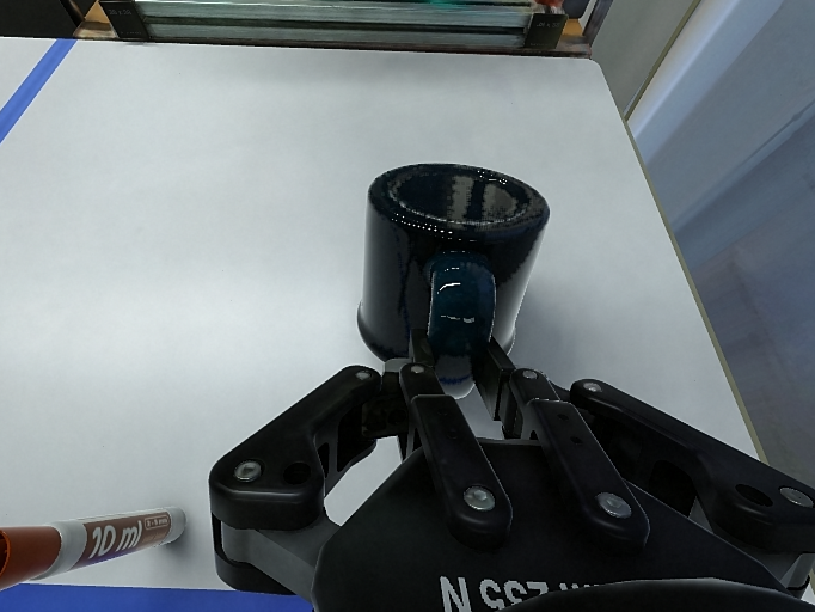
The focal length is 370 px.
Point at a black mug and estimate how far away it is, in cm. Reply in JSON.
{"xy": [453, 216], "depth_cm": 17.4}
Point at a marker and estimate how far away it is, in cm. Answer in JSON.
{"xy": [93, 532], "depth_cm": 14.2}
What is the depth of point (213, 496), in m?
0.074
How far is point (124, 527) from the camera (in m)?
0.160
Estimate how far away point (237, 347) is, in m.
0.258
